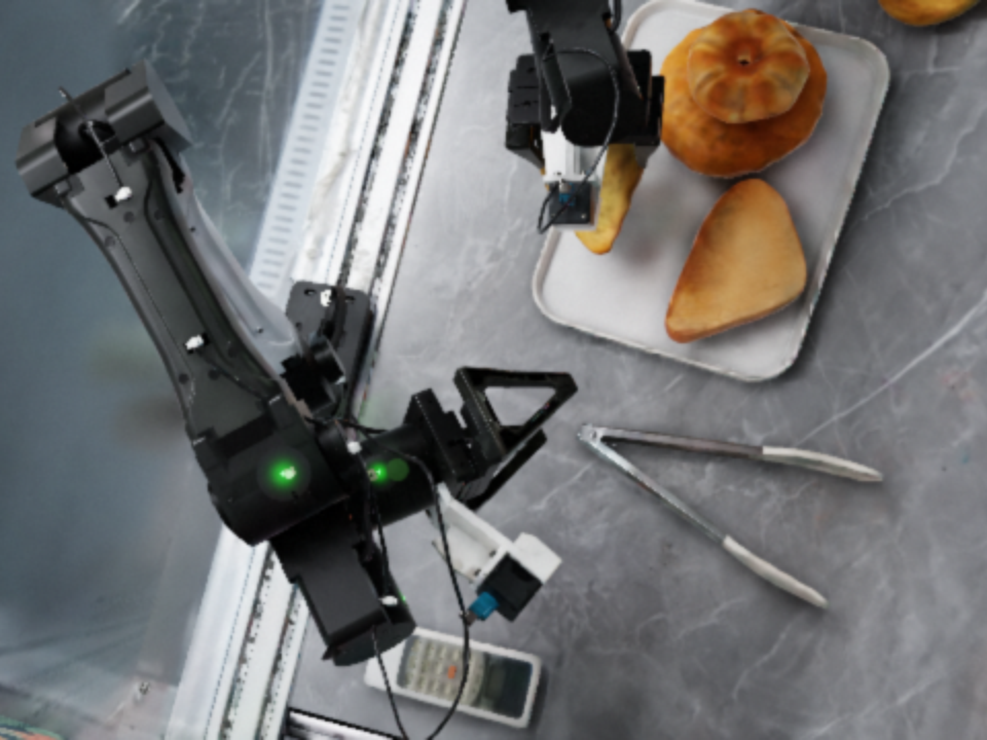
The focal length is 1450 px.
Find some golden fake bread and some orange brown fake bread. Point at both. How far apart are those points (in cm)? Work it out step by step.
Golden fake bread: at (751, 87), depth ≈ 113.5 cm
Orange brown fake bread: at (735, 237), depth ≈ 115.3 cm
Gap in the image plane ≈ 11.6 cm
Depth gap = 115.3 - 113.5 = 1.8 cm
Straight-line distance = √(gap in the image plane² + depth gap²) = √(11.6² + 1.8²) = 11.7 cm
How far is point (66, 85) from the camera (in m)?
1.372
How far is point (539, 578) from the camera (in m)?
0.911
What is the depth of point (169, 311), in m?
0.840
